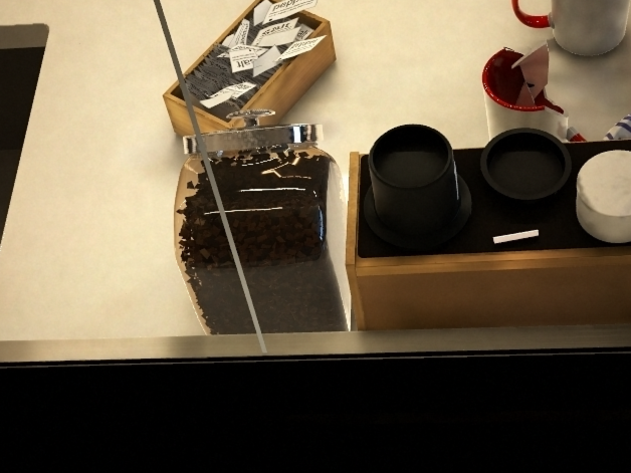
Does the gap between the lens and the spot at [455, 244] exceed 190 cm?
No.
Tell me how far it is between the black cap at [513, 162] and the spot at [490, 160]. [cm]
That's roughly 1.9 cm.
The black container at [406, 160] or the spot at [550, 18], which one's closer?
The black container at [406, 160] is closer to the camera.
what depth is the black cap at [513, 162] at
[cm]
Maybe 114.0 cm.
distance camera the spot at [573, 305]
[cm]
Approximately 114.3 cm.
